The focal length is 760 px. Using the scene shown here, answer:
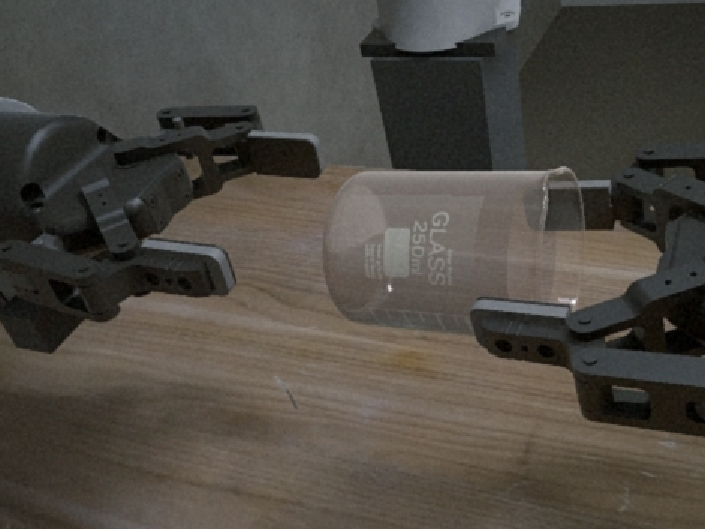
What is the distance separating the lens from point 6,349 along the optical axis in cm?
61.5

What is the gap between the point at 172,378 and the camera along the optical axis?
1.792ft

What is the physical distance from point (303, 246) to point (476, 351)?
0.655ft

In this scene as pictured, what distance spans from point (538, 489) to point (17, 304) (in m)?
0.298

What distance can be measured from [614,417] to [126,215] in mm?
230

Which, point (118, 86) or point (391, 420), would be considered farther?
point (118, 86)

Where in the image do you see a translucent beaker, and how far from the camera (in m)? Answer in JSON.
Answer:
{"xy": [391, 233], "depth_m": 0.301}

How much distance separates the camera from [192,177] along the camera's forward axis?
0.777 meters

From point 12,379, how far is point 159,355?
0.115 m

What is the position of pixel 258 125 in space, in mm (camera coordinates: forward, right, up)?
(404, -49, 73)

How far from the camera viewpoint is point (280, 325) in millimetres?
566

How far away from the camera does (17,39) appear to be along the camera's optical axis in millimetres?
994

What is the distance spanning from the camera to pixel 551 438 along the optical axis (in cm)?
43.4

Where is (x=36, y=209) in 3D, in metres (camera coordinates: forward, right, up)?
(0.366, -0.148, 0.026)

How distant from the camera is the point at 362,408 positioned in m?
0.485

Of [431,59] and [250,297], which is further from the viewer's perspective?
[431,59]

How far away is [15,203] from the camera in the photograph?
363 mm

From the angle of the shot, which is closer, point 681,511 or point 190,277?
point 190,277
